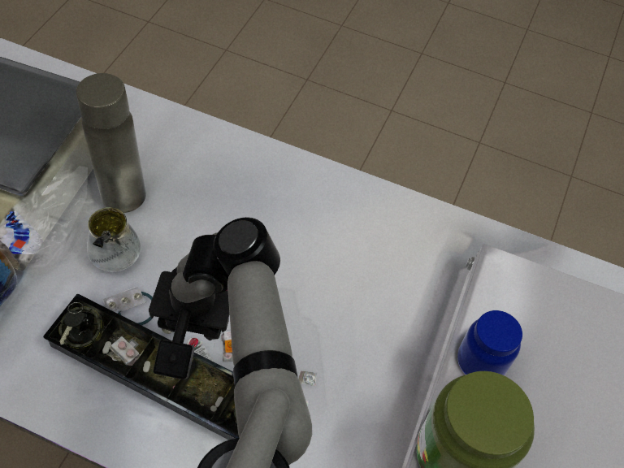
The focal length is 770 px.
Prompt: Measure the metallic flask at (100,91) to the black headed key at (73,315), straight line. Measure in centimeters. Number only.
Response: 32.3

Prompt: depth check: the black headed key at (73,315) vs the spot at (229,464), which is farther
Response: black headed key at (73,315)

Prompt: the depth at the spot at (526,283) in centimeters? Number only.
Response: 115.6

